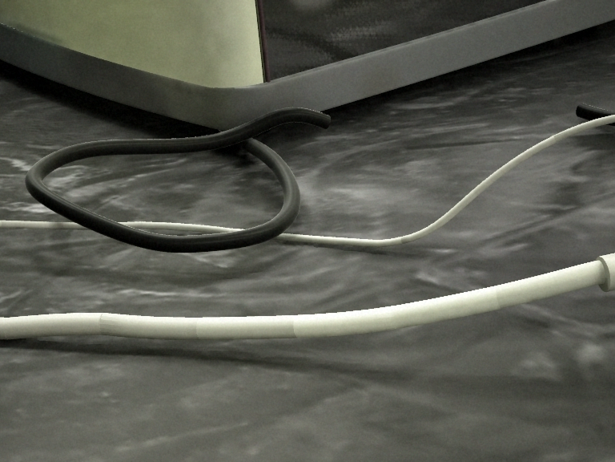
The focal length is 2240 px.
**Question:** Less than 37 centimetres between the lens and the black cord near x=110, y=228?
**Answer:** No.

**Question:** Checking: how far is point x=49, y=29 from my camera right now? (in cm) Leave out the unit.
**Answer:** 104.1

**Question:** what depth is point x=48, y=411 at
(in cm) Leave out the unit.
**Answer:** 74.6

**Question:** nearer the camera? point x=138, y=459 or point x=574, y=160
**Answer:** point x=138, y=459

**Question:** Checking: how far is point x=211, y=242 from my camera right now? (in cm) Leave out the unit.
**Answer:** 84.5

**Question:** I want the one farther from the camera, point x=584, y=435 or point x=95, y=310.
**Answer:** point x=95, y=310

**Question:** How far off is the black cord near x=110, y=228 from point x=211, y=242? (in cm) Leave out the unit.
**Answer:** 3.9

